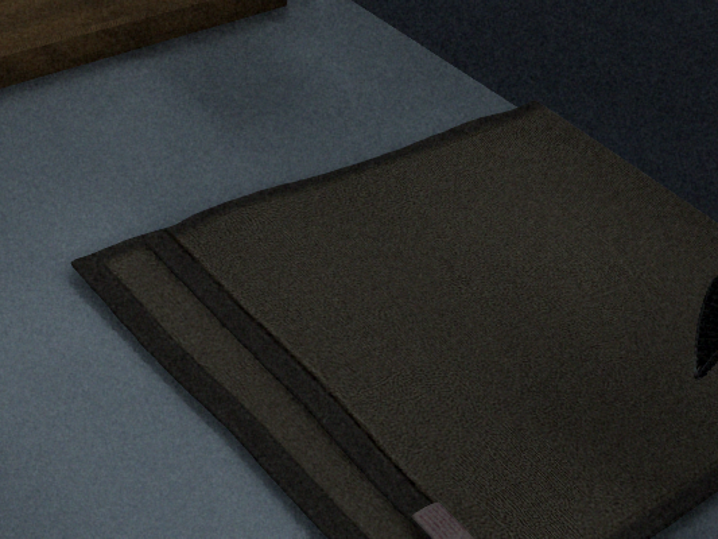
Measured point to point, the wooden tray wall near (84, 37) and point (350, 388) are 0.37 meters apart.
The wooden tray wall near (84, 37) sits 0.89 meters from the camera.
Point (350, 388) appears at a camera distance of 0.68 meters.
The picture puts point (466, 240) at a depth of 0.81 meters.
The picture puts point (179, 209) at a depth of 0.80 meters.
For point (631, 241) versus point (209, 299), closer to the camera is point (209, 299).
